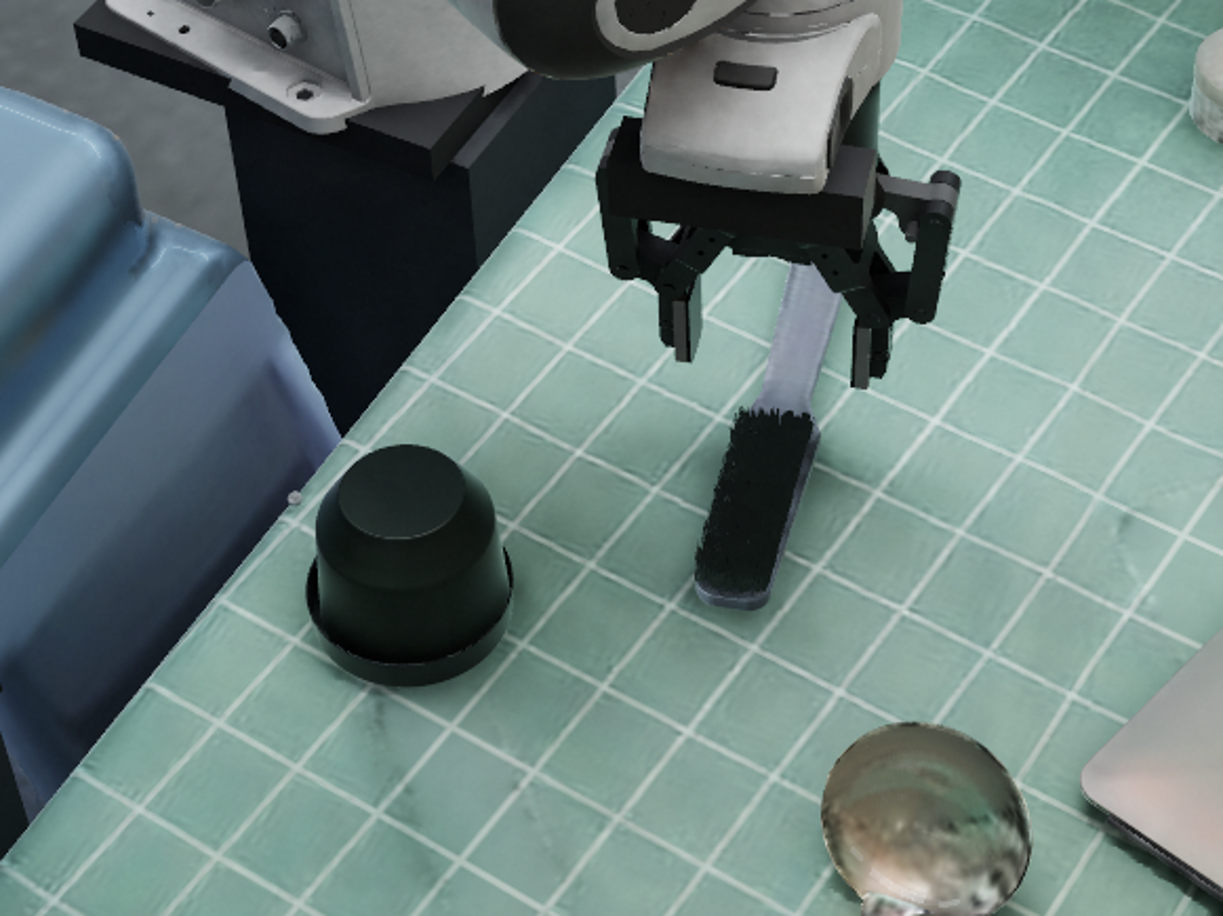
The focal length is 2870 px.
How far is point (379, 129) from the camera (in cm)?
132.9
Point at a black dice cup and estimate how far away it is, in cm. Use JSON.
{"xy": [388, 561], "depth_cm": 108.8}
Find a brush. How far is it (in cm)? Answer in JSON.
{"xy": [733, 556], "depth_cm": 113.6}
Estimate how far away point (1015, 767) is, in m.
1.086
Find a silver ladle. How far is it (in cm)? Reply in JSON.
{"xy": [920, 801], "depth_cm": 105.1}
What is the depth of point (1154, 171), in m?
1.313
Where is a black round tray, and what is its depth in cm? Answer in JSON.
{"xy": [440, 666], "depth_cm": 111.6}
